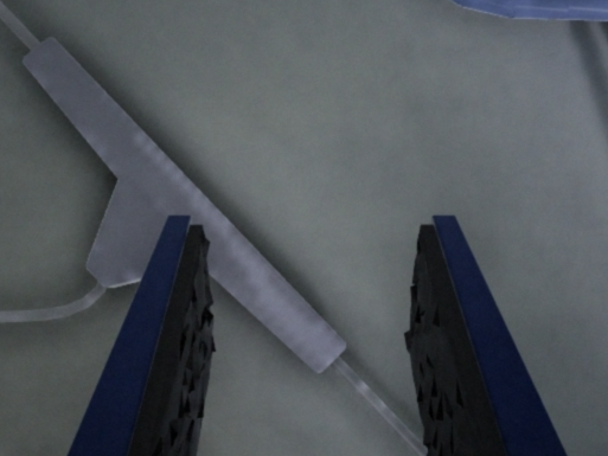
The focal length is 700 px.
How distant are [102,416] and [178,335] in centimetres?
1.6

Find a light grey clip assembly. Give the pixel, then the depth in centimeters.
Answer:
(119,141), 15.5 centimeters

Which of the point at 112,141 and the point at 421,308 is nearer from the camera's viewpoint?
the point at 421,308

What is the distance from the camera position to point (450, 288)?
95 millimetres

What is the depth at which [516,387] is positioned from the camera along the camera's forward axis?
0.078m

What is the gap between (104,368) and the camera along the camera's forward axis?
8.1 cm

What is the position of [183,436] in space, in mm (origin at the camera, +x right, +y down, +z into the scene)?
(-16, 27, 90)

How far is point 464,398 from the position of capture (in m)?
0.080

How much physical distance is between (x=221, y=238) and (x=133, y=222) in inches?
0.77

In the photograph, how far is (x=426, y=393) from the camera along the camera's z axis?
0.335 ft

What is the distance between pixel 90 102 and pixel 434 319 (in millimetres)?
99

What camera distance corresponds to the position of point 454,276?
9.6cm

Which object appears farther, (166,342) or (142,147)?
(142,147)

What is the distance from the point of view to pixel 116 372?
8.0 cm

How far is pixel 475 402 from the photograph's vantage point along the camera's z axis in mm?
77

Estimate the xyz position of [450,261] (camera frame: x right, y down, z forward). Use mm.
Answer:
(21, 5, 100)

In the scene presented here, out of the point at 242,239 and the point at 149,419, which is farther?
the point at 242,239
